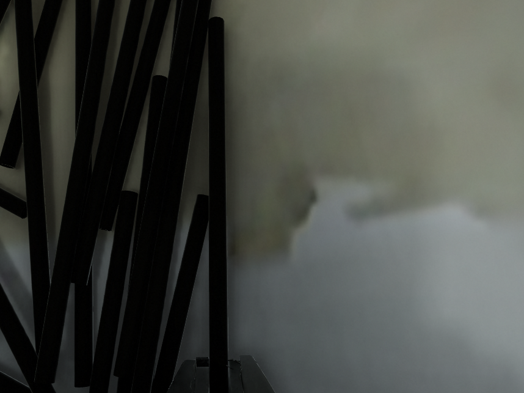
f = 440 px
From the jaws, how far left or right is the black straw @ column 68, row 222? Should be 3.4 cm to the left.
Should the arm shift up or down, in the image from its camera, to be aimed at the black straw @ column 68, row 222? Needs to go up.
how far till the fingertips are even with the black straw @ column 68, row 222 Roughly 2.1 cm.
